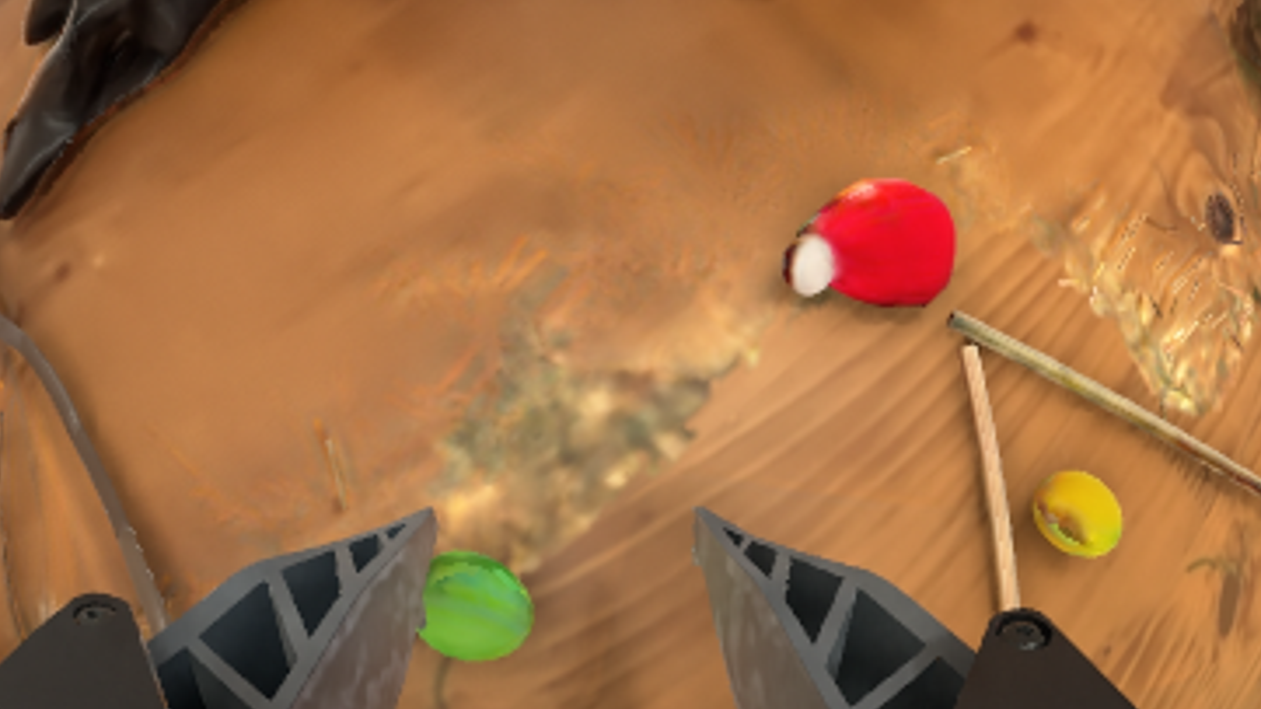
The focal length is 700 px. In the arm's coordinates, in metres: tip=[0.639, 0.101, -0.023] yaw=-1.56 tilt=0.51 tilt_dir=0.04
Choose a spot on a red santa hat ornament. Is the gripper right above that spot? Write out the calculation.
Red santa hat ornament: pixel (906, 249)
Spot straight below the gripper: (570, 548)
Gap right in the image ≈ 0.086 m
Gap up in the image ≈ 0.070 m
Image right, in the arm's axes = (cos(yaw), sin(yaw)) = (cos(-1.56), sin(-1.56)) = (0.011, -1.000)
Image up, in the arm's axes = (-sin(yaw), cos(yaw)) = (1.000, 0.011)
Move = gap right · image right + gap up · image up = 0.086 · (0.011, -1.000) + 0.070 · (1.000, 0.011) = (0.071, -0.085) m
Target = tip + move = (0.639, 0.101) + (0.071, -0.085) = (0.710, 0.016) m
Distance to move = √(0.071² + (-0.085)²) = 0.111 m
Lined up (within 0.02 m)? 0.111 ≥ 0.02, so no
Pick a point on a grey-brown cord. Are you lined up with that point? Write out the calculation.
Grey-brown cord: pixel (110, 504)
Spot straight below the gripper: (570, 548)
Gap right in the image ≈ -0.127 m
Gap up in the image ≈ 0.000 m
Image right, in the arm's axes = (cos(yaw), sin(yaw)) = (cos(-1.56), sin(-1.56)) = (0.011, -1.000)
Image up, in the arm's axes = (-sin(yaw), cos(yaw)) = (1.000, 0.011)
Move = gap right · image right + gap up · image up = -0.127 · (0.011, -1.000) + 0.000 · (1.000, 0.011) = (-0.001, 0.127) m
Target = tip + move = (0.639, 0.101) + (-0.001, 0.127) = (0.638, 0.228) m
Distance to move = √((-0.001)² + 0.127²) = 0.127 m
Lined up (within 0.02 m)? 0.127 ≥ 0.02, so no
